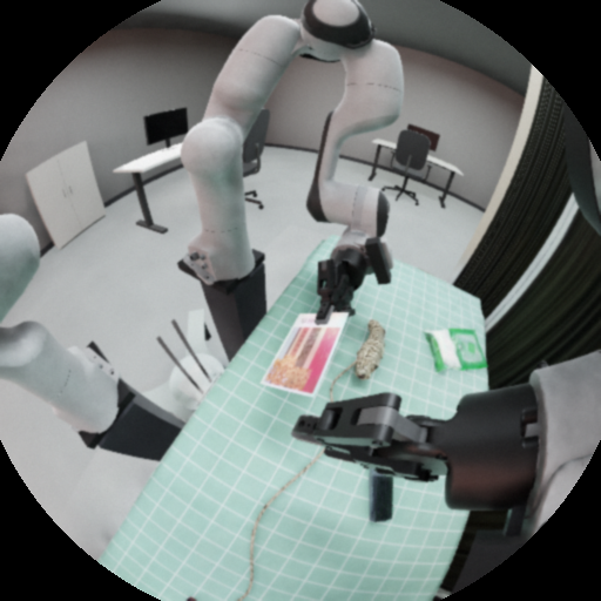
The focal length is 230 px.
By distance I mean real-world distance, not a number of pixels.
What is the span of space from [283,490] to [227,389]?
0.709 feet

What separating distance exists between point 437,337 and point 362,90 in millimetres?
542

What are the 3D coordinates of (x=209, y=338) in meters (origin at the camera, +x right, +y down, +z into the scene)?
(-0.527, 0.221, 1.238)

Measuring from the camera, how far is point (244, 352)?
458mm

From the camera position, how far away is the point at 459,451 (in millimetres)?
72

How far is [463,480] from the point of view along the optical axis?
2.46 inches

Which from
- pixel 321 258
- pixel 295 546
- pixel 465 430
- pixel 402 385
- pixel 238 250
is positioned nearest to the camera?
pixel 465 430

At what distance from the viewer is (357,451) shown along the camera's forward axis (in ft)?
0.384

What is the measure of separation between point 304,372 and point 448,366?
15.35 inches

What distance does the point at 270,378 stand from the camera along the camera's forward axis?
29.9 cm

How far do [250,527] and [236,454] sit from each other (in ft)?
0.455

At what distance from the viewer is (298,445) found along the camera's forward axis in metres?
0.344

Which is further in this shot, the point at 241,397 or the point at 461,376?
the point at 461,376

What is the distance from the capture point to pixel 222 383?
1.339 feet

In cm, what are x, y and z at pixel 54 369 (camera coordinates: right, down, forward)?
(-36.5, 10.2, 18.4)

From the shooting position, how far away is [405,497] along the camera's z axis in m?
0.273

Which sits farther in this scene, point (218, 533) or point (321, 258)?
point (321, 258)
